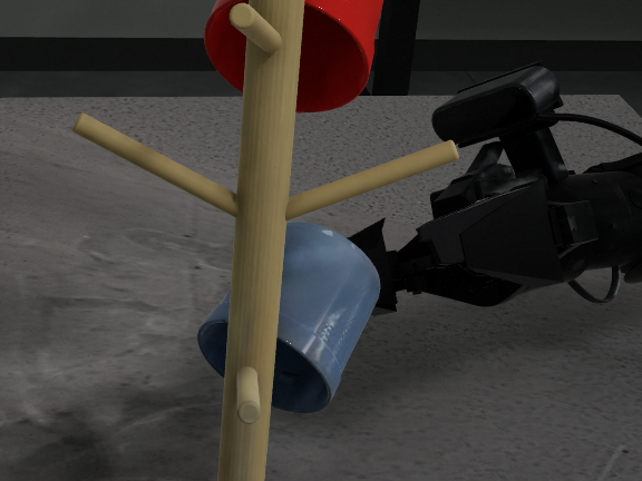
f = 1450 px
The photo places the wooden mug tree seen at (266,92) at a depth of 59.1 cm.
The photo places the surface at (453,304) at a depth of 100.3 cm.
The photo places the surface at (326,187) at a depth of 62.2 cm.
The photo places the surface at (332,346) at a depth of 68.6 cm.
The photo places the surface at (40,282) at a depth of 98.0 cm.
